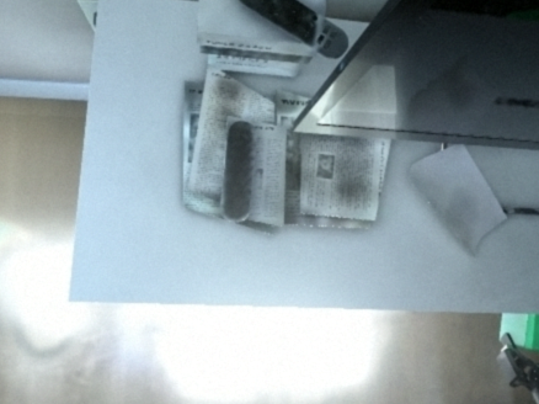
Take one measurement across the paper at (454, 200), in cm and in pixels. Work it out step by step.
Actual size ~ 9.2 cm
Endpoints: (439, 214), (483, 177)
Apparent size = sqrt((483 - 439)**2 + (214 - 177)**2) = 57 px
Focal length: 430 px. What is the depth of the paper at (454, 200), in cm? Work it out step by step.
Depth = focal length * actual size / apparent size = 430 * 9.2 / 57 = 69.4 cm
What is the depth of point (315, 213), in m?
0.614
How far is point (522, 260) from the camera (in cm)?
68.1
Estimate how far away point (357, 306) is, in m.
0.634
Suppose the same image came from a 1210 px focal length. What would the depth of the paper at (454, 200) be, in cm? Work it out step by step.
Depth = focal length * actual size / apparent size = 1210 * 9.2 / 57 = 195.3 cm
